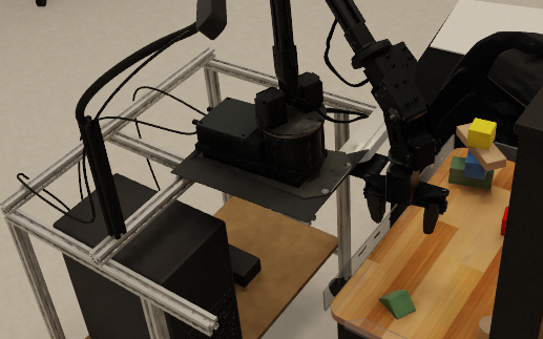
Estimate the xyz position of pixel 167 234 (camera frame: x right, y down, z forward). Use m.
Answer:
(-0.166, 0.104, 1.199)

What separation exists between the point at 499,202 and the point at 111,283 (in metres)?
0.609

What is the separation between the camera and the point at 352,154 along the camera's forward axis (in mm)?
1174

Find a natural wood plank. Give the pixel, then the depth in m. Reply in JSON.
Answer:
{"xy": [497, 159], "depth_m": 1.074}

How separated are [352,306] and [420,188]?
0.180 metres

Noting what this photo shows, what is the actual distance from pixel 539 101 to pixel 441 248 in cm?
41.1

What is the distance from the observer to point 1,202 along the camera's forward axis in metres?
1.161

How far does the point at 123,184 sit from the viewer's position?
4.280 feet

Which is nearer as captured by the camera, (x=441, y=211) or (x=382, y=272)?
(x=441, y=211)

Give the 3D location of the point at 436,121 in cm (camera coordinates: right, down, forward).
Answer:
(28.5, -8.5, 135.1)

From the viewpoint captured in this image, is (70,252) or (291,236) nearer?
(70,252)

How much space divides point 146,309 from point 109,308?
0.253 m

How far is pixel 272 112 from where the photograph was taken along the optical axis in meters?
1.055

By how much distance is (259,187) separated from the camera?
1.130 m

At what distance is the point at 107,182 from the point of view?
1025mm

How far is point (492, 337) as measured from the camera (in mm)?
829

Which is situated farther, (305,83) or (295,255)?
(295,255)

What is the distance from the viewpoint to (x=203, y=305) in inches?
48.87
